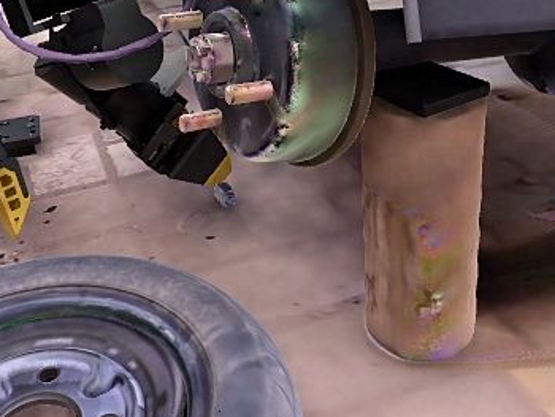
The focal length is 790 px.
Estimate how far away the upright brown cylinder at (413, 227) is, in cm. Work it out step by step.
Real size ≈ 8.2 cm
Edges: (363, 227), (478, 229)
Apparent size = √((478 − 363)² + (229 − 227)²) = 115 px
Depth = focal length × real size ÷ apparent size = 790 × 8.2 ÷ 115 = 56.3 cm
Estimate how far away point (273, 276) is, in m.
0.71
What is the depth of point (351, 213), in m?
0.80
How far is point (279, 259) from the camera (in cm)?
73.7
